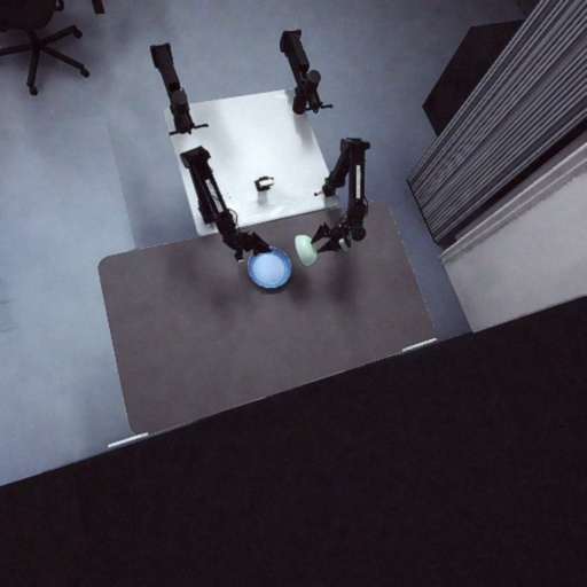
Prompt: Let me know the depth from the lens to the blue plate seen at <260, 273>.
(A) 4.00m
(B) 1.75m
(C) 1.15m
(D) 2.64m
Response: (B)

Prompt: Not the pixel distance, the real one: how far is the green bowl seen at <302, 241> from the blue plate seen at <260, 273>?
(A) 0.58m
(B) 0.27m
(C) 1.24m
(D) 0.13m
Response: (B)

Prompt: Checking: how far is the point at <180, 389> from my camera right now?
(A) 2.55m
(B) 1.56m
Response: (B)

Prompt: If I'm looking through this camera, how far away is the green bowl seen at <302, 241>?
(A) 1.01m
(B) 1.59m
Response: (B)

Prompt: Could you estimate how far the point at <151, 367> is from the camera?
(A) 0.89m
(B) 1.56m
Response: (B)

